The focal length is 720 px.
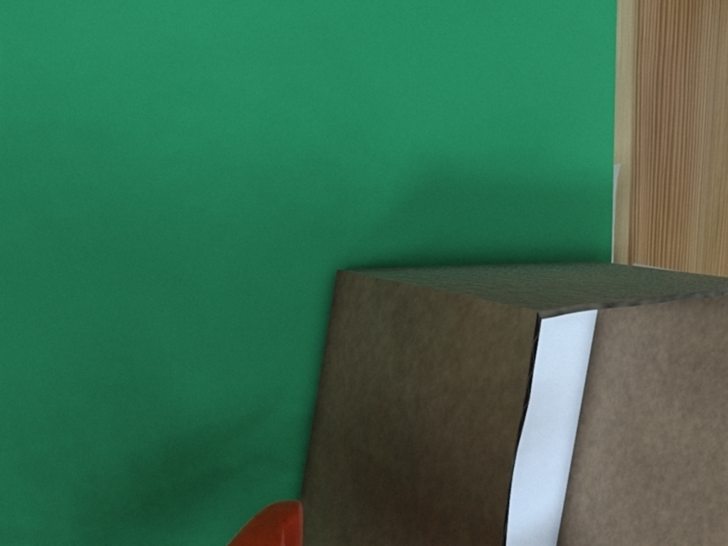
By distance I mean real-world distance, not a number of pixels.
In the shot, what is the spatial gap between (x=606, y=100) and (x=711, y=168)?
0.382ft

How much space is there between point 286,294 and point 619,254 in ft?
0.548

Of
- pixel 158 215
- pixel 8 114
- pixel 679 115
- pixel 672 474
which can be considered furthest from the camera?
pixel 679 115

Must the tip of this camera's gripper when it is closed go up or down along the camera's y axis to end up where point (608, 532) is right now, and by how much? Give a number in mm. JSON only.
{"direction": "down", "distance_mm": 42}

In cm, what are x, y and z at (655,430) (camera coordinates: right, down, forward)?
(9.3, 5.0, 22.8)

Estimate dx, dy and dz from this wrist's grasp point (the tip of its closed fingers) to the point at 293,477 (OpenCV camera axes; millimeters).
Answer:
(-18, 3, 31)

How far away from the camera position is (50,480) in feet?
0.419

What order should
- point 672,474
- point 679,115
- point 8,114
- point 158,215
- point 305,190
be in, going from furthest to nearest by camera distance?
point 679,115 > point 672,474 > point 305,190 > point 158,215 > point 8,114

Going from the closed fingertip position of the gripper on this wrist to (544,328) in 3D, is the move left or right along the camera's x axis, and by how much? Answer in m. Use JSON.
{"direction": "right", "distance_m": 0.054}

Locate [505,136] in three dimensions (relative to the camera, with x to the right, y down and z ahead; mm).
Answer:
(39, -38, 199)

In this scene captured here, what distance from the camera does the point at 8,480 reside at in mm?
123

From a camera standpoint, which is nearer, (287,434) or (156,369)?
(156,369)

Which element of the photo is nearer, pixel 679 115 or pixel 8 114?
pixel 8 114

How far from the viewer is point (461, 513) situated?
0.135 m

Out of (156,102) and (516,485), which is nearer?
(156,102)

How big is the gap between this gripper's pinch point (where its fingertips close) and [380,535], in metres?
0.017

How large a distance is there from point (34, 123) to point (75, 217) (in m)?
0.017

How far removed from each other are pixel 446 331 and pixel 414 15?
7.7cm

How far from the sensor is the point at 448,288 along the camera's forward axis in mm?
146

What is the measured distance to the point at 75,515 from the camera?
0.434 ft

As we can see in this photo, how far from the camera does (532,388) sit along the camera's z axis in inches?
8.86

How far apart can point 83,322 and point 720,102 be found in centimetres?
28.9

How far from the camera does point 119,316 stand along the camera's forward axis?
0.430ft

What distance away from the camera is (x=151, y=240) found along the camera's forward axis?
0.436ft

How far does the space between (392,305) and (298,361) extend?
27 mm

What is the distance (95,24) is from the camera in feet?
0.390

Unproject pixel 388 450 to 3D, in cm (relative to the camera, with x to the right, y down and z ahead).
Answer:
(0.5, 3.7, 14.9)
